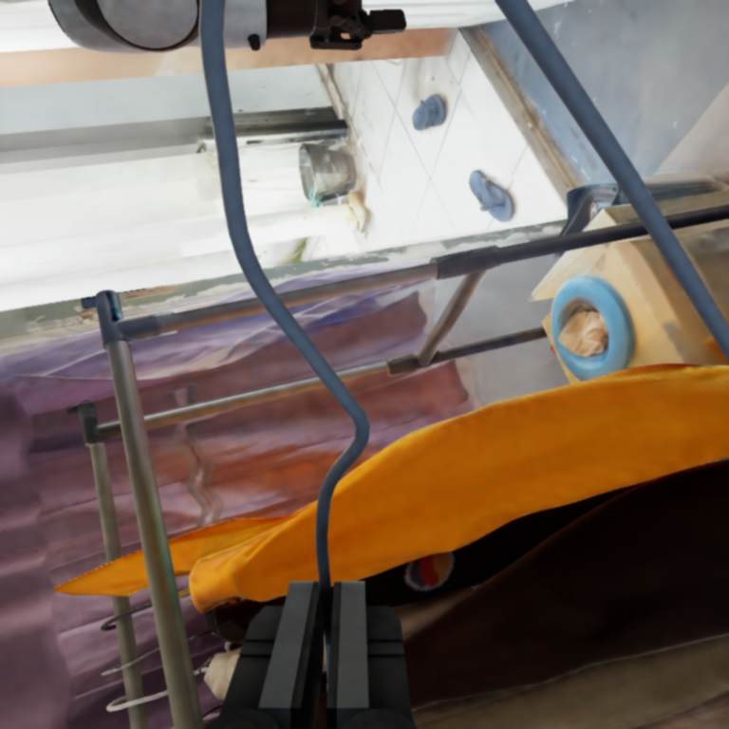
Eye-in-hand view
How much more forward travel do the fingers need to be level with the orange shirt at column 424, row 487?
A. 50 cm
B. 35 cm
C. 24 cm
B. 35 cm
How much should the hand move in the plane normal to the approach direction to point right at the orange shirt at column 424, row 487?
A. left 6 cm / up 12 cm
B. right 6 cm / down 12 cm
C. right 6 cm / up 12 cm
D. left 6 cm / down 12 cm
B. right 6 cm / down 12 cm
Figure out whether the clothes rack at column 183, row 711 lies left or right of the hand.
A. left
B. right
A. left
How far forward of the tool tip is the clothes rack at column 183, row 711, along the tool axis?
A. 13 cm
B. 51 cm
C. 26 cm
C. 26 cm
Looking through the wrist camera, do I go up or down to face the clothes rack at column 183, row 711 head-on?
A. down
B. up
A. down
